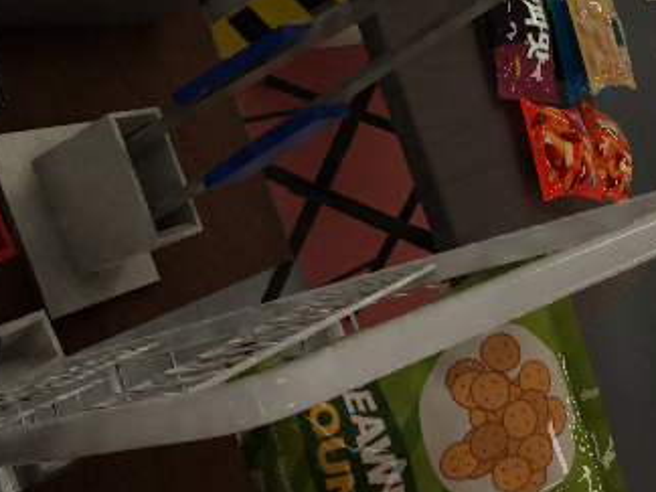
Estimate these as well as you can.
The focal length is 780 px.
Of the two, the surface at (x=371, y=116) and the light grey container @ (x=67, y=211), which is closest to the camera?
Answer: light grey container @ (x=67, y=211)
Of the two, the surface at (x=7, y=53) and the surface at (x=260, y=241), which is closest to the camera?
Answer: surface at (x=7, y=53)
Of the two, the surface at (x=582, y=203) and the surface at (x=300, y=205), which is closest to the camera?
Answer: surface at (x=582, y=203)
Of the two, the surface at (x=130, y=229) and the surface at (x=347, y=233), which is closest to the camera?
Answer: surface at (x=130, y=229)
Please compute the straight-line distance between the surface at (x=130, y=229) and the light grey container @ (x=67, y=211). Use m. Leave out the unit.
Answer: 0.043
